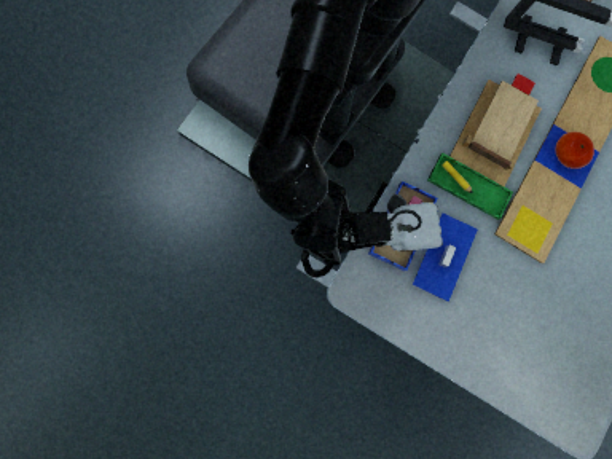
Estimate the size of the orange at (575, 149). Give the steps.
Physical size ≈ 7.1 cm
Edges: (557, 158), (591, 142)
Size in the image = √((591 - 557)² + (158 - 142)²) = 38 px
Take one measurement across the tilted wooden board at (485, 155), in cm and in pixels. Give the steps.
Physical size ≈ 28.2 cm
Edges: (463, 200), (525, 76)
Size in the image = √((525 - 463)² + (200 - 76)²) = 139 px
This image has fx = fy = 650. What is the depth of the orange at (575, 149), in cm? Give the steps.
Distance = focal length × physical size / size in the image = 650 × 7.1 / 38 = 121.4 cm
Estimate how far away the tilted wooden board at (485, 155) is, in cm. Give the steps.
Distance = focal length × physical size / size in the image = 650 × 28.2 / 139 = 131.9 cm
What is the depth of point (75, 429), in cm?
172.6
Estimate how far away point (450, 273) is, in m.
1.240
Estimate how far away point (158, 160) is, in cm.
190.9
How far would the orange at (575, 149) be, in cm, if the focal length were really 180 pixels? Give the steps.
Distance = focal length × physical size / size in the image = 180 × 7.1 / 38 = 33.6 cm
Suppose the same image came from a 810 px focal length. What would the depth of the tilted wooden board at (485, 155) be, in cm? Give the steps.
Distance = focal length × physical size / size in the image = 810 × 28.2 / 139 = 164.3 cm
